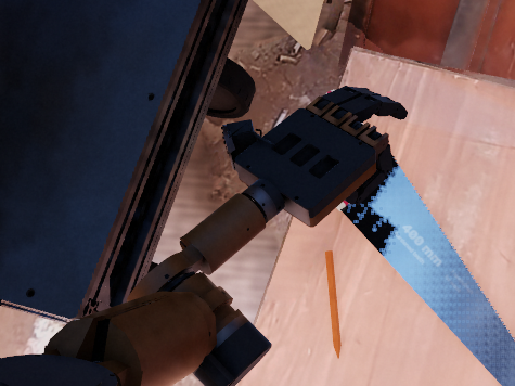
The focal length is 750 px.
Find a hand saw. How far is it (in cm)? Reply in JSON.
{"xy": [400, 205], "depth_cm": 106.4}
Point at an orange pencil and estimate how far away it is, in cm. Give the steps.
Pixel: (331, 291)
Edges: (328, 250), (338, 358)
Apparent span = √((338 - 328)² + (358 - 250)²) = 108 px
Real span ≈ 15.0 cm
Distance = focal length × real span / apparent span = 750 × 15.0 / 108 = 104.2 cm
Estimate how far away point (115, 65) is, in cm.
89.3
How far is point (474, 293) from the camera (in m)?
1.012
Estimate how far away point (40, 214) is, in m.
0.835
